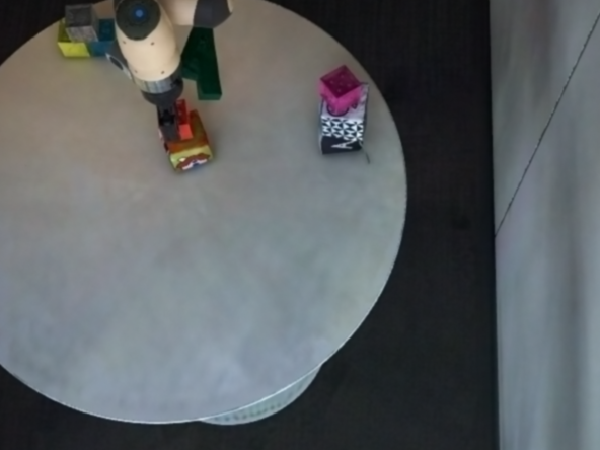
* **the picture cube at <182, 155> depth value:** 1.7 m
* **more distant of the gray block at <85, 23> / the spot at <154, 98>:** The gray block at <85, 23>
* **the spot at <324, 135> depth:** 1.7 m
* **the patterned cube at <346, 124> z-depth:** 1.7 m
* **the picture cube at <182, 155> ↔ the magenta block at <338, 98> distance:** 0.3 m
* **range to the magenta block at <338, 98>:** 1.6 m
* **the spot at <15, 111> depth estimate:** 1.9 m
